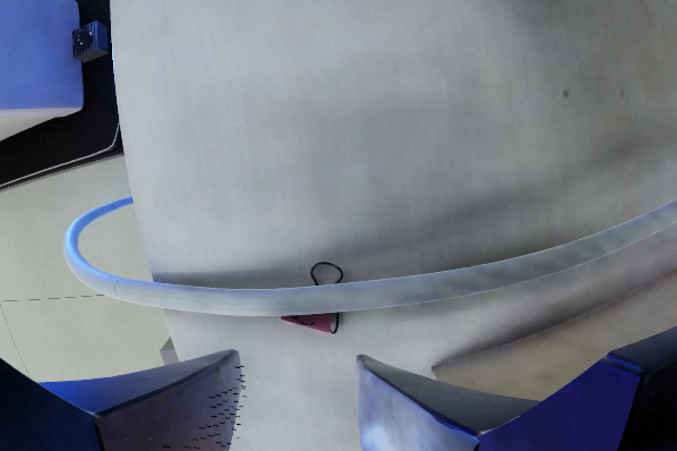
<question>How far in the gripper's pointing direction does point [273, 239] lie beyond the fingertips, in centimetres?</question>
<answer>Estimated 2 cm.</answer>
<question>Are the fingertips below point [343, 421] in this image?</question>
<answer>No.</answer>
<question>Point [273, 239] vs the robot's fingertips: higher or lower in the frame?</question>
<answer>Point [273, 239] is higher in the frame.</answer>
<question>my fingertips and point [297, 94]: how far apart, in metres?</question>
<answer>Close to 0.08 m.</answer>
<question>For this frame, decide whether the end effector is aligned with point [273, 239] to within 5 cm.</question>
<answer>Yes.</answer>
